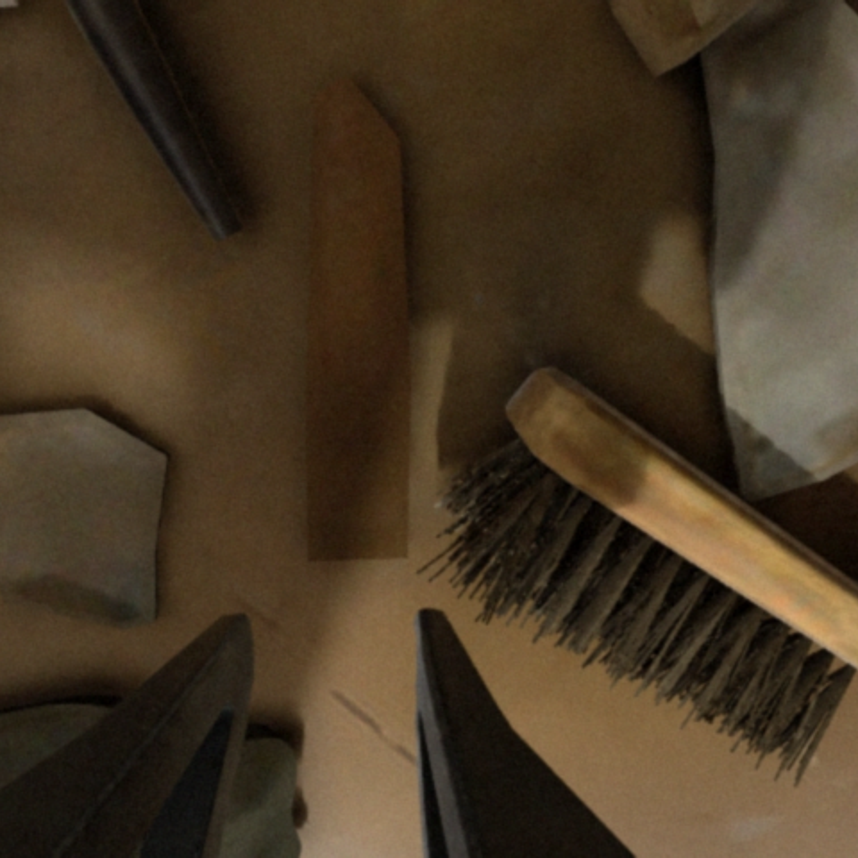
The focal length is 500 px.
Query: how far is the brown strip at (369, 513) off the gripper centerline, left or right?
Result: right 0.006m
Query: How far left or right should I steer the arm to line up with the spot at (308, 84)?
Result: left 0.004m
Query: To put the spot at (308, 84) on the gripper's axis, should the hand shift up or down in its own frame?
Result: up
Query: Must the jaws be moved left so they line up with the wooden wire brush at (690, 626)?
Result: no
